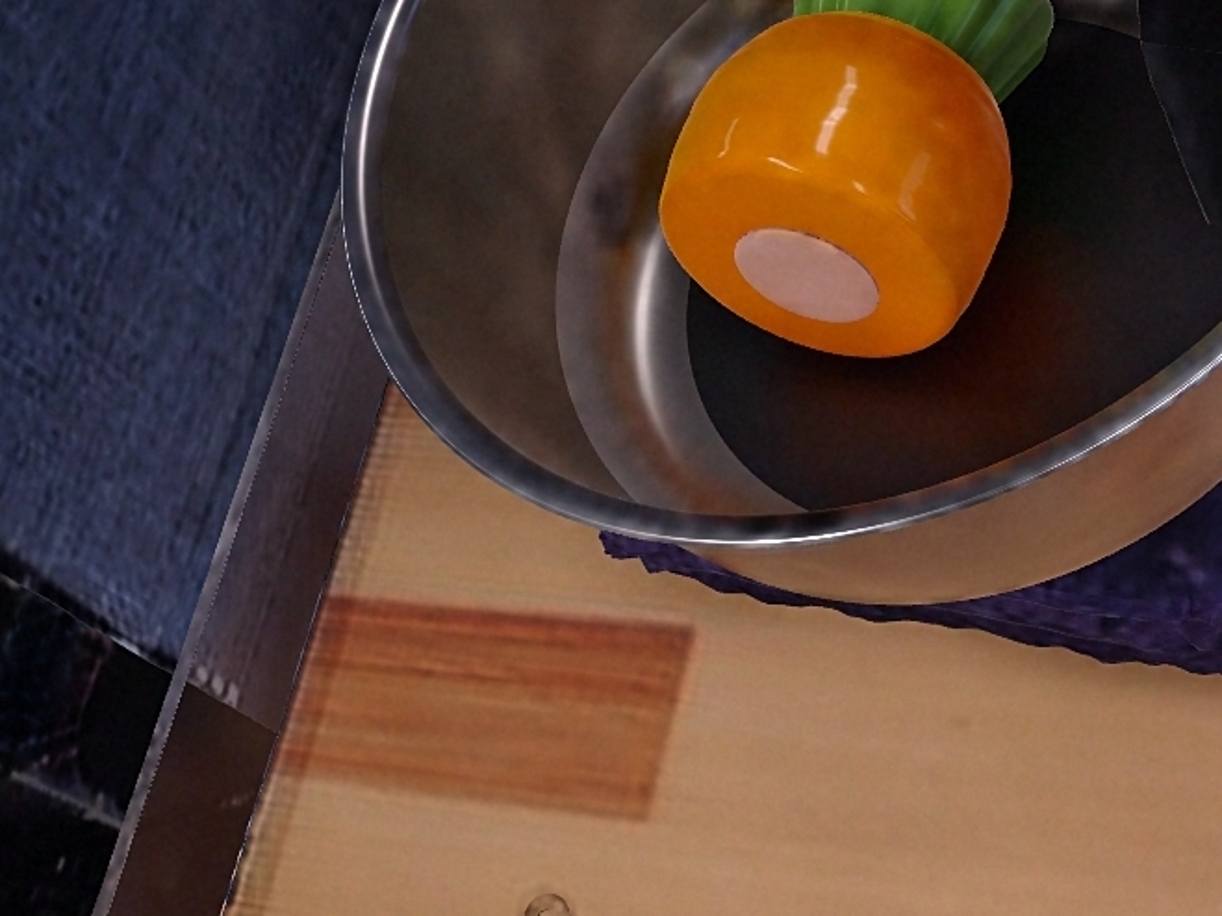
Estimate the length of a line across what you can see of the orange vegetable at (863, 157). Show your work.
True size ≈ 3.6 cm
Edges: (689, 116), (1010, 193)
Size in pixels = √((1010 - 689)² + (193 - 116)²) = 330 px
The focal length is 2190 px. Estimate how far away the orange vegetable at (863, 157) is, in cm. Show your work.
Depth = focal length · true size / size in pixels = 2190 · 3.6 / 330 = 23.9 cm
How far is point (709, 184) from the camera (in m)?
0.235
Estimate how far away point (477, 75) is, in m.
0.258
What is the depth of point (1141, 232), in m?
0.254
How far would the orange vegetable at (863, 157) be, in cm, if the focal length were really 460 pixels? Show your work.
Depth = focal length · true size / size in pixels = 460 · 3.6 / 330 = 5.0 cm
